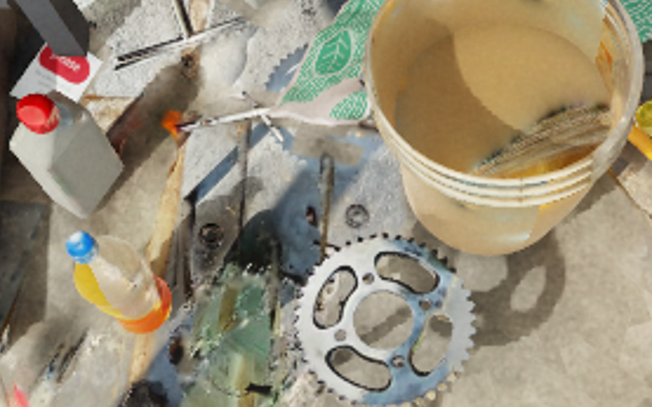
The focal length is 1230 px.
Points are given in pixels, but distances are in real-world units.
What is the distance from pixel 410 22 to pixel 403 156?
6.87 inches

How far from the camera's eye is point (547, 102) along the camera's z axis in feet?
4.34

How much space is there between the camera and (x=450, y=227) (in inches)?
52.78

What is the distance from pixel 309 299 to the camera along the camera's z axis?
1243mm

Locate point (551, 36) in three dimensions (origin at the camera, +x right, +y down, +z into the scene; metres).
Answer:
(0.241, -0.179, 1.338)

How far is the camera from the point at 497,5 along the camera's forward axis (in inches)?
52.33

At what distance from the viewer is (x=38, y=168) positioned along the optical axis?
1.34 m

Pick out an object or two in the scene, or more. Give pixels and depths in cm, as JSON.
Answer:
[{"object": "metal sprocket", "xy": [408, 377], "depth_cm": 120.7}, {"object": "grey oil bottle", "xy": [78, 139], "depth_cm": 135.4}, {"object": "yellowed bucket", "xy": [511, 41], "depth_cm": 134.9}]

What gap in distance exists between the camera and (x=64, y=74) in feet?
5.09

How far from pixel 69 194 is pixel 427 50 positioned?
44.0 centimetres

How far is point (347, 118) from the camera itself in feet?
3.97

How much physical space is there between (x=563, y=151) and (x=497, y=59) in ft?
0.41

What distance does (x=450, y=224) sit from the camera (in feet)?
4.37

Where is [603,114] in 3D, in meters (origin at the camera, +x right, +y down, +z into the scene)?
(0.287, -0.094, 1.306)
